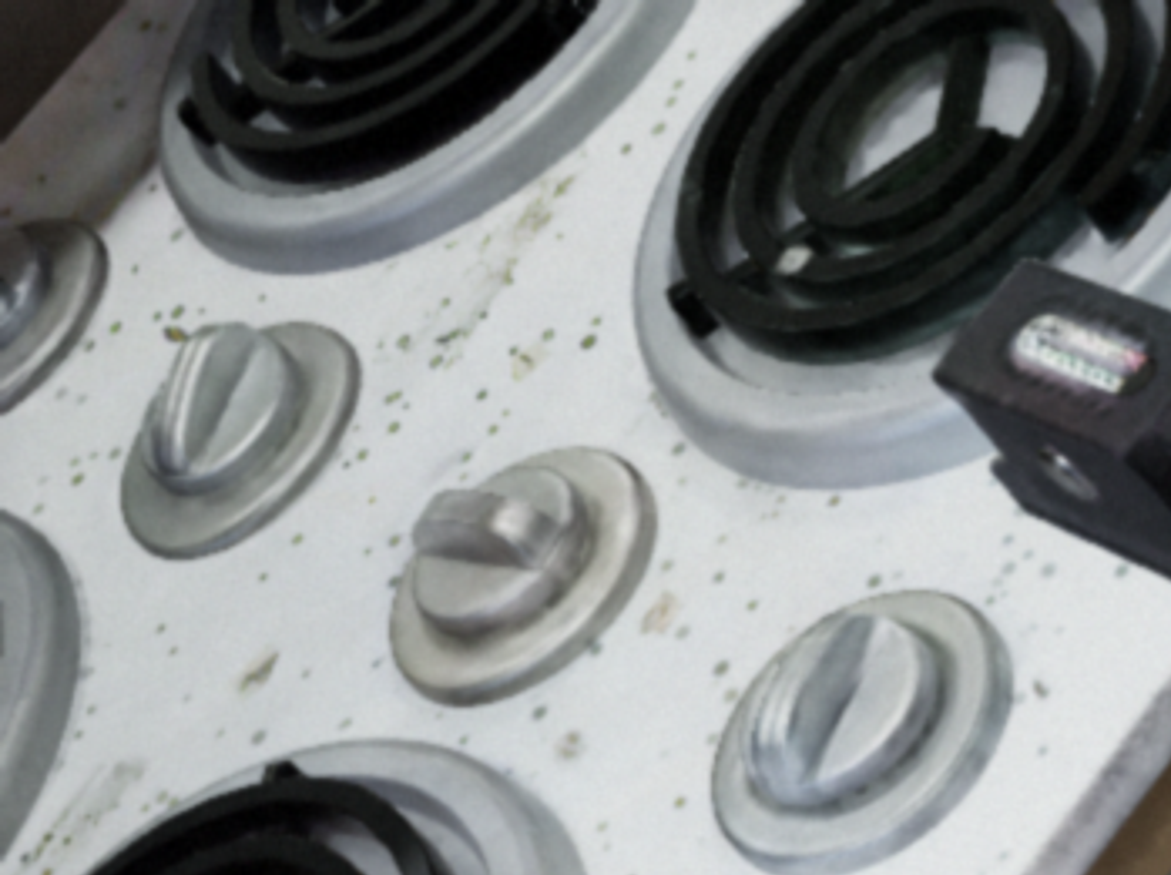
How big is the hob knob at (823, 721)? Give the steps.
Real size ≈ 3.4 cm
Edges: (758, 787), (912, 633)
Apparent size = √((912 − 758)² + (787 − 633)²) = 218 px
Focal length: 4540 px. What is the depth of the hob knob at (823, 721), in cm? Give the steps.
Depth = focal length × real size ÷ apparent size = 4540 × 3.4 ÷ 218 = 70.8 cm
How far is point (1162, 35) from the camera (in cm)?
78.5
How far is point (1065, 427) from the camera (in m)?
0.454
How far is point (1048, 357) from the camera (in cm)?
46.0
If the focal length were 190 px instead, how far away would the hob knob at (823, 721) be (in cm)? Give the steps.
Depth = focal length × real size ÷ apparent size = 190 × 3.4 ÷ 218 = 3.0 cm
